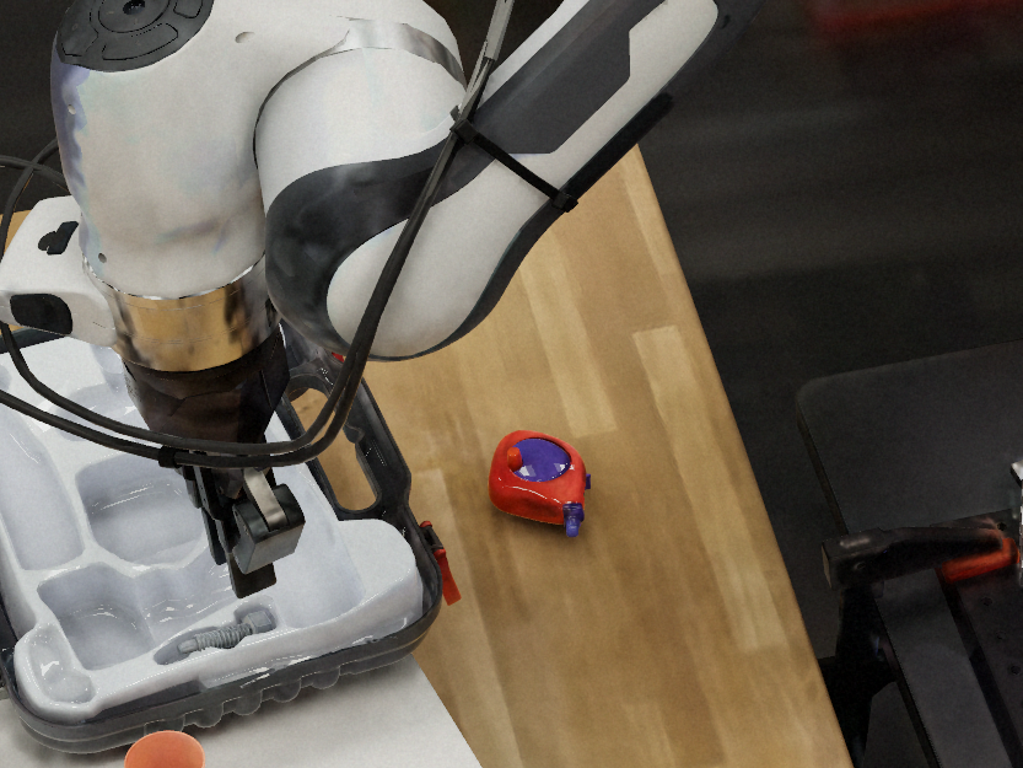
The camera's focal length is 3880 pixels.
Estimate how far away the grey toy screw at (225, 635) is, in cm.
205.9
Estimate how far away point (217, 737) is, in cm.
197.5
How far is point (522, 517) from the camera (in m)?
2.224
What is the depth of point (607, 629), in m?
2.162
